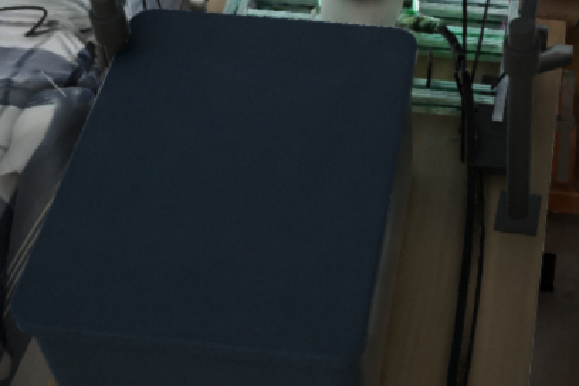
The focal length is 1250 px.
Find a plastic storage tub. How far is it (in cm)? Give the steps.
Pixel: (210, 206)
Edges: (49, 208), (399, 248)
Span in pixels = sqrt((399 - 49)^2 + (248 - 208)^2) = 352 px
True span: about 42.3 cm
Depth = focal length * true span / span in pixels = 1250 * 42.3 / 352 = 150.2 cm
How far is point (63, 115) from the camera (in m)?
2.037
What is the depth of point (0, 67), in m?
2.108
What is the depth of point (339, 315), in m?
1.333
